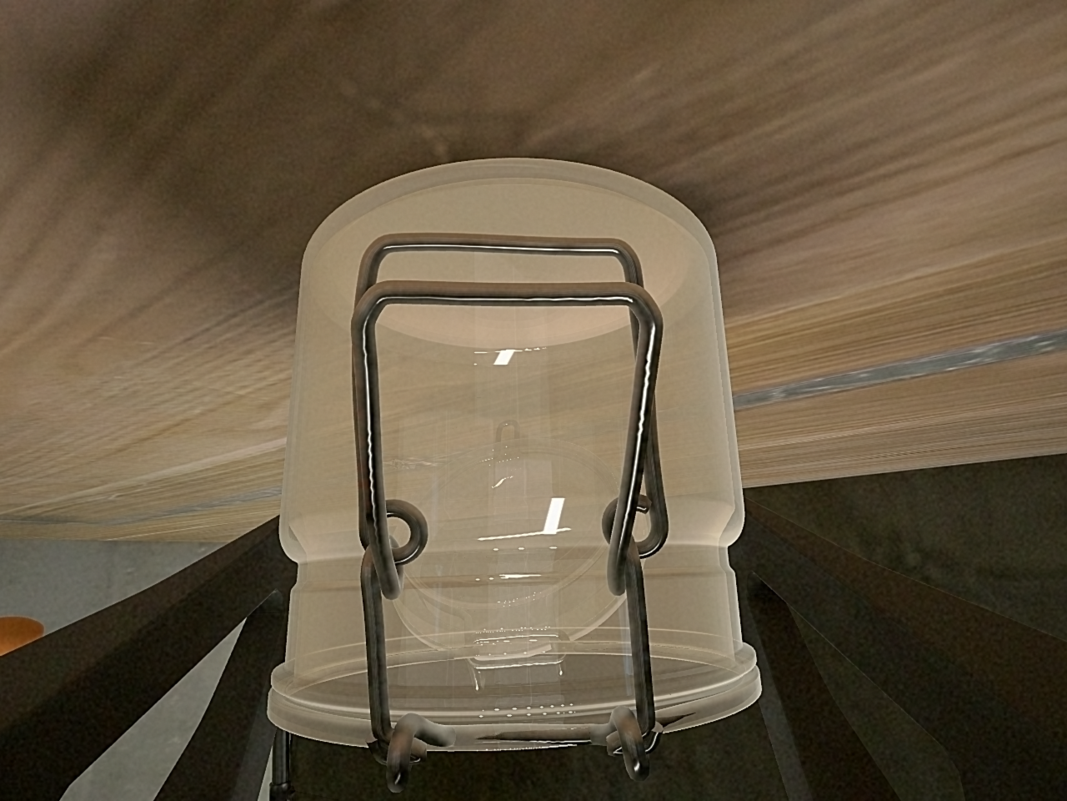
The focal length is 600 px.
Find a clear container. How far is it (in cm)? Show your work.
Pixel: (583, 375)
Opposite edges: (490, 158), (516, 749)
Apparent size = √((516 − 490)² + (749 − 158)²) = 592 px
Real size ≈ 7.3 cm
Depth = focal length × real size / apparent size = 600 × 7.3 / 592 = 7.4 cm
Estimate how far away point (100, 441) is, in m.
0.246
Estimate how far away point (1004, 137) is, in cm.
8.7
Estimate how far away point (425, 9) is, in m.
0.064
